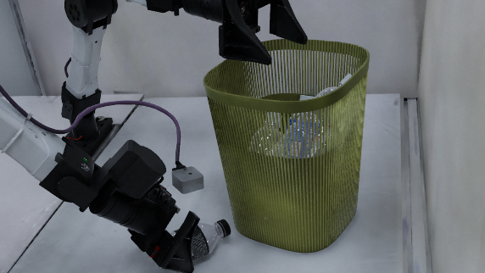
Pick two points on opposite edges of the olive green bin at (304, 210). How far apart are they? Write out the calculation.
Physical size ≈ 24.8 cm
Opposite edges: (216, 138), (361, 150)
Size in the image = sqrt((361 - 216)^2 + (150 - 138)^2) = 145 px
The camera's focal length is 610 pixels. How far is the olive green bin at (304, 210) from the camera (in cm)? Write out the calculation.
Distance from the camera = focal length * physical size / size in the image = 610 * 24.8 / 145 = 104.3 cm
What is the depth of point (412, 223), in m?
1.11
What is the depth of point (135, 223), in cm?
96.3
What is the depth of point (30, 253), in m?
1.18
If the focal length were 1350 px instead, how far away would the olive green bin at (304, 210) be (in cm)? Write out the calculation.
Distance from the camera = focal length * physical size / size in the image = 1350 * 24.8 / 145 = 230.9 cm
